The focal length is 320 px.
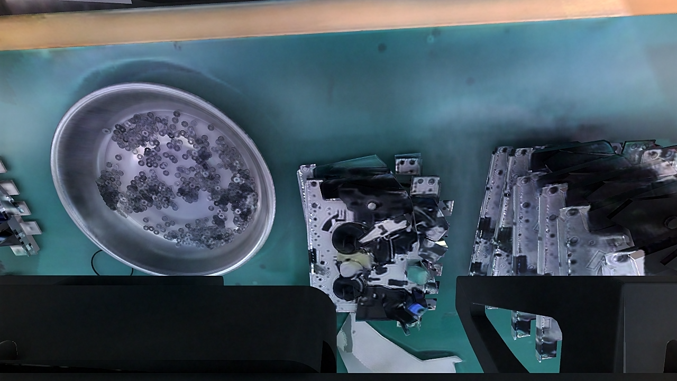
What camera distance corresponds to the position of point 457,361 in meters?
0.29

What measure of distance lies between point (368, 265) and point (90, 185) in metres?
0.19

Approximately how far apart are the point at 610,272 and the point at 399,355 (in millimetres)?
204

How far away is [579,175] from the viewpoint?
0.524 ft

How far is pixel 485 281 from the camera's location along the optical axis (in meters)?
0.11

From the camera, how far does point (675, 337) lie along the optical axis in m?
0.06

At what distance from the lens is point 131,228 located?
0.742 ft

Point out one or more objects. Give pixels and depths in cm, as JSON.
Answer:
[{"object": "small washers", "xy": [223, 197], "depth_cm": 21.5}, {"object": "stacked metal components", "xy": [16, 234], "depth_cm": 22.3}, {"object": "metal dish", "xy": [81, 151], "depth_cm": 19.4}]

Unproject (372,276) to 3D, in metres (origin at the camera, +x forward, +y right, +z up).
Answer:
(0.216, 0.023, -0.058)

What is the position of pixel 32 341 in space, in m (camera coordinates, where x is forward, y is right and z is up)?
(0.048, -0.046, -0.023)

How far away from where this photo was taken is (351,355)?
0.922 ft

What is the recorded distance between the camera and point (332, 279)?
0.725 ft

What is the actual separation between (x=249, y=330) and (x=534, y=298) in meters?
0.08

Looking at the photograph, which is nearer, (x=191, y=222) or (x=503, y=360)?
(x=503, y=360)

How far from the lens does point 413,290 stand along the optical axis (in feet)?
0.72

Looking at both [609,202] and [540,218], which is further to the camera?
[540,218]

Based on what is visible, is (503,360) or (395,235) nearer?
(503,360)

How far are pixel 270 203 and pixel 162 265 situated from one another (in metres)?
0.10
